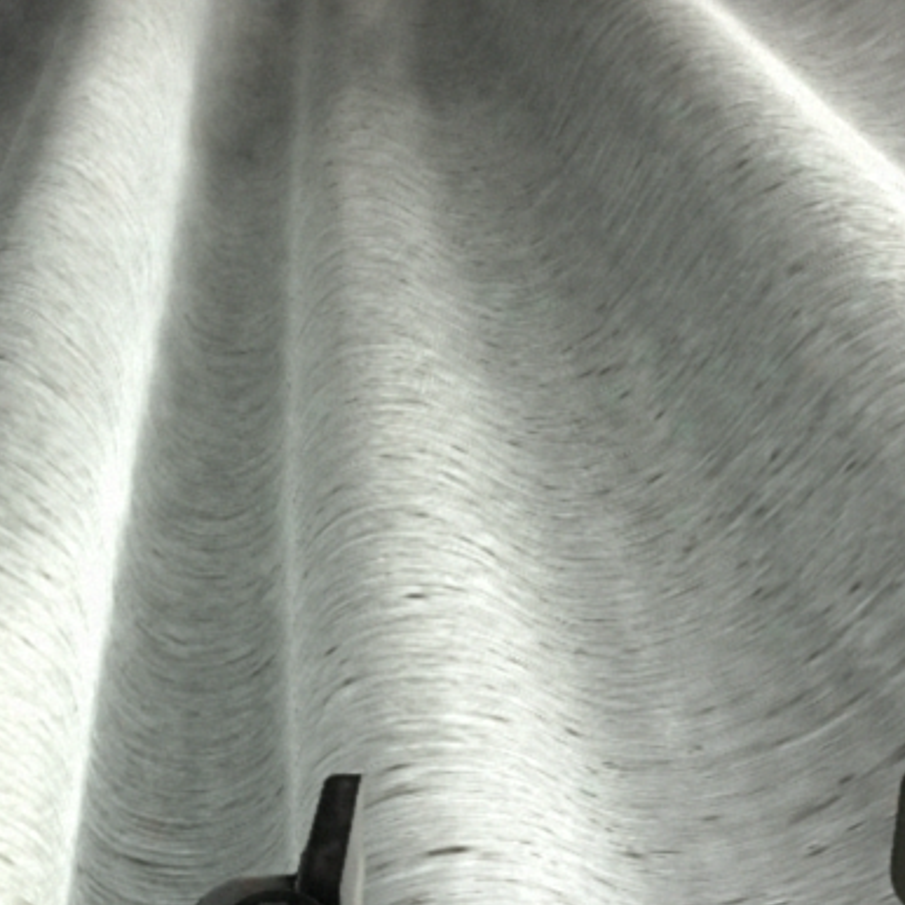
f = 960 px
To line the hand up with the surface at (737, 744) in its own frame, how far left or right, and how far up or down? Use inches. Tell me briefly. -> You'd move 3.0 in right and 2.4 in down.
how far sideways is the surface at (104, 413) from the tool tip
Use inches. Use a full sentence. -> Compared with the fingertips, the surface at (104, 413) sits off to the side by 5.7 in left.
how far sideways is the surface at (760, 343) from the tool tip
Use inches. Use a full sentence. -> Compared with the fingertips, the surface at (760, 343) sits off to the side by 4.2 in right.
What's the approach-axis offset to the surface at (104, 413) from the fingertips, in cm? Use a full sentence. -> The surface at (104, 413) lies ahead of the gripper tips, along the gripper axis, by 18.1 cm.
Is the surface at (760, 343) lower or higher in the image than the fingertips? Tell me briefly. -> In the image, the surface at (760, 343) appears higher than the fingertips.
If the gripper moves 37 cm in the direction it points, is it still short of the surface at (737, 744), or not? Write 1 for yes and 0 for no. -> 0
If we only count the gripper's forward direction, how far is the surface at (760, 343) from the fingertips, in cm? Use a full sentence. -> The forward offset of the surface at (760, 343) from the gripper's fingertips along the tool axis is 26.0 cm.
